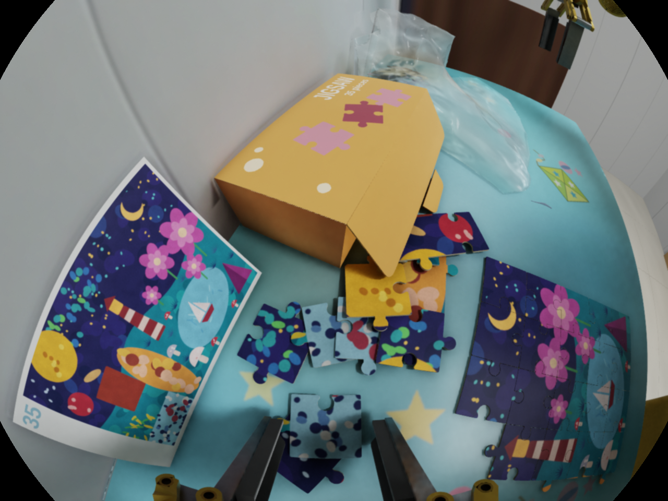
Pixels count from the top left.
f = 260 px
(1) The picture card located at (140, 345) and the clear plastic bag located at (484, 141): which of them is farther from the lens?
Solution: As for the picture card located at (140, 345) and the clear plastic bag located at (484, 141), the farther away is the clear plastic bag.
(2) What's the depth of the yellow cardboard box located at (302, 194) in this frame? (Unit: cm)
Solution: In camera coordinates, the yellow cardboard box located at (302, 194) has a depth of 16.3 cm.
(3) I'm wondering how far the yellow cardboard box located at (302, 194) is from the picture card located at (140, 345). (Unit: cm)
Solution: The distance from the picture card located at (140, 345) to the yellow cardboard box located at (302, 194) is 14.0 cm.
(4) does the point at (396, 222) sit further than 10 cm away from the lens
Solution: yes
